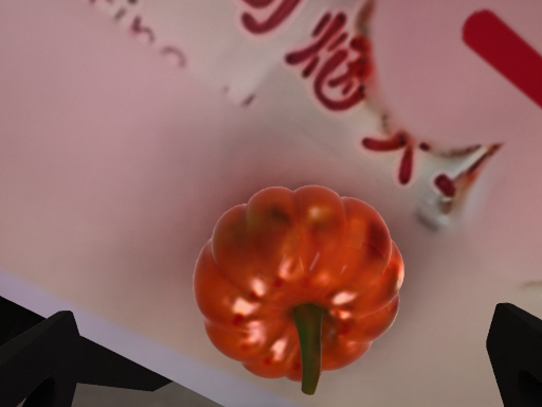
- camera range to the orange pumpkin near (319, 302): 177 mm.
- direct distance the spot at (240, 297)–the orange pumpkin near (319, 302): 30 mm.
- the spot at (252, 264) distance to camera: 170 mm.
